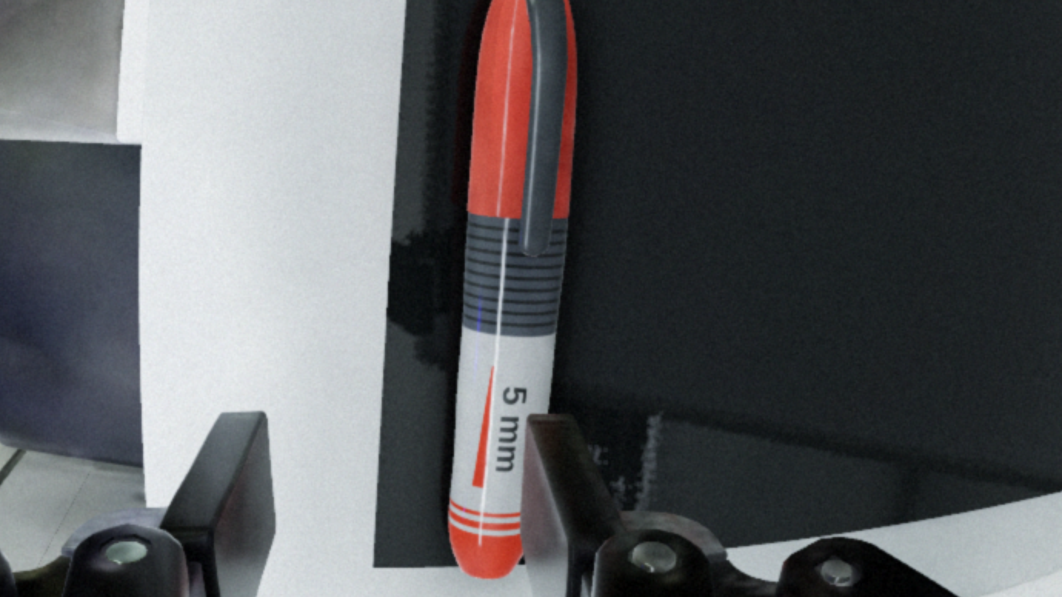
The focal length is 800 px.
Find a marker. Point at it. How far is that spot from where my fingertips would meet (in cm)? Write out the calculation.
Where the fingertips would meet: pixel (397, 468), depth ≈ 12.1 cm
Marker: pixel (488, 410), depth ≈ 17.0 cm
Ahead = object depth − fingertip depth = 17.0 − 12.1 = 4.9 cm
Right of the fingertips ≈ 1.9 cm
Down from the fingertips ≈ 0.0 cm
Distance = √(ahead² + right² + down²) = √(4.9² + 1.9² + 0.0²) = 5.3 cm
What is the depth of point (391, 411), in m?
0.182
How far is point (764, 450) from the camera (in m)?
0.199
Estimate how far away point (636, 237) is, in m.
0.183
